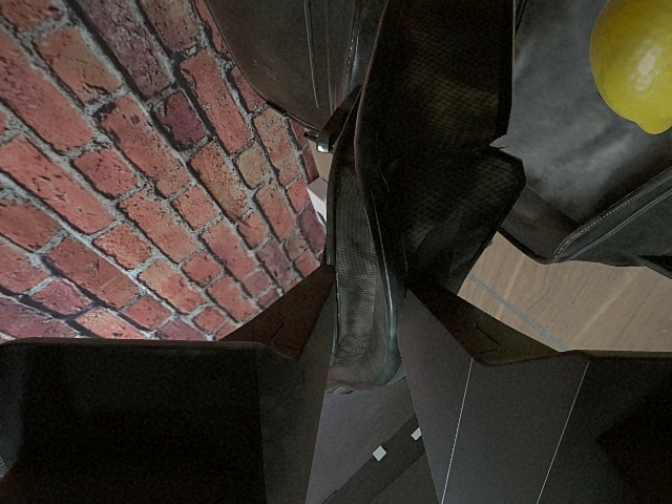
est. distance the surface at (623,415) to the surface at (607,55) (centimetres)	20.2
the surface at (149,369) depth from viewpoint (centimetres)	3.8
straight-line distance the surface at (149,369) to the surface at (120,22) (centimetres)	63.2
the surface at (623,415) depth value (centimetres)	4.0
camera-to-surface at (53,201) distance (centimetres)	59.4
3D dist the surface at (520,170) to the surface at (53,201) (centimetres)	69.9
